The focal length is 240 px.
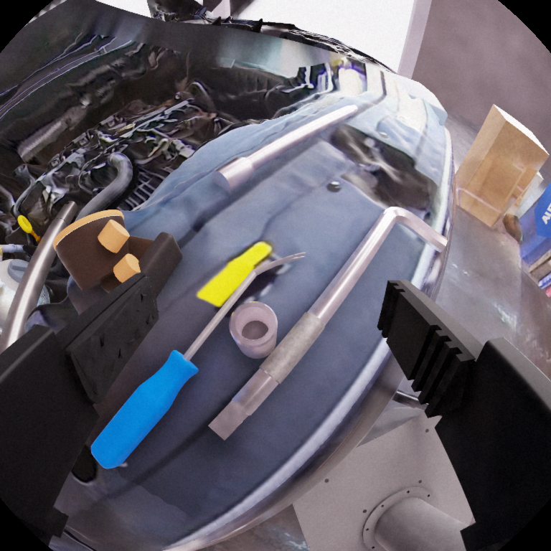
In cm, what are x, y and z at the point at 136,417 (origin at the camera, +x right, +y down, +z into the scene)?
(-8.0, 8.2, 10.9)

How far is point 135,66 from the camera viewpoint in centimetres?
44.7

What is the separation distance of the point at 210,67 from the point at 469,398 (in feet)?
2.303

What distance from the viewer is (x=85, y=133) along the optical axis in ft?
1.338

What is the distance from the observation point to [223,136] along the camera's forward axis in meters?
0.285

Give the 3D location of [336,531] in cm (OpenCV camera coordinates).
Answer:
(16.9, 70.9, 38.9)

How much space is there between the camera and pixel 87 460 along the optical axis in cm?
10.2

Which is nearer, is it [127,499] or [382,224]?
[127,499]

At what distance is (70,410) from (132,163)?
451 millimetres

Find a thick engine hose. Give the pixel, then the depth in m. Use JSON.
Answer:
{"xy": [102, 204], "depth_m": 0.295}

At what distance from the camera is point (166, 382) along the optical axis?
0.402 feet

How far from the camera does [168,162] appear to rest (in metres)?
0.391

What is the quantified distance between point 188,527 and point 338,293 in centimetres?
21.1

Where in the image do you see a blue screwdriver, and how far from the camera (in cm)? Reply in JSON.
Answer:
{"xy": [130, 427], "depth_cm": 10.5}

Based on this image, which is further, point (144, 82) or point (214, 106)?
point (144, 82)

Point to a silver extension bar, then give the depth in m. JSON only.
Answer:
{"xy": [260, 157], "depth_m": 0.196}

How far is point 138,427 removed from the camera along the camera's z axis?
0.350ft

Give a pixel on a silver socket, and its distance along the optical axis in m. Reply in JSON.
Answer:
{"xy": [244, 329], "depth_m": 0.141}

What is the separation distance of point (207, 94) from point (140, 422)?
1.958 ft

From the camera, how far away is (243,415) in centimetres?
12.0

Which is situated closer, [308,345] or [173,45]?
[308,345]
